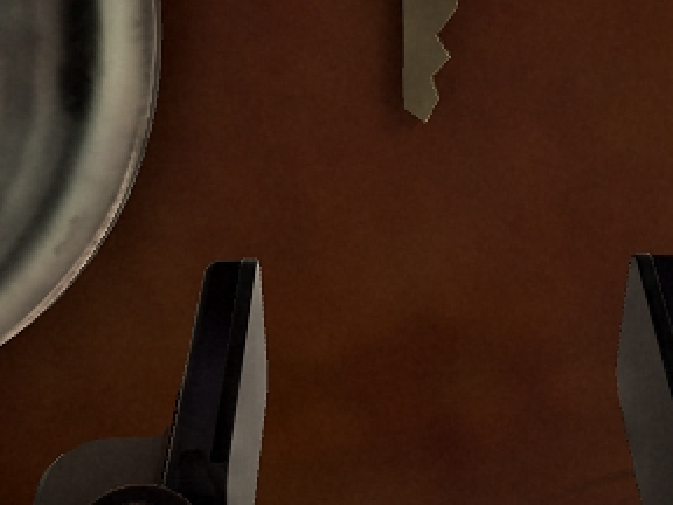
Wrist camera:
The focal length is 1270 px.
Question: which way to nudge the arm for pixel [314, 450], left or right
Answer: Left

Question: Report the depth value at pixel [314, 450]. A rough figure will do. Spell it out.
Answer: Eleven inches

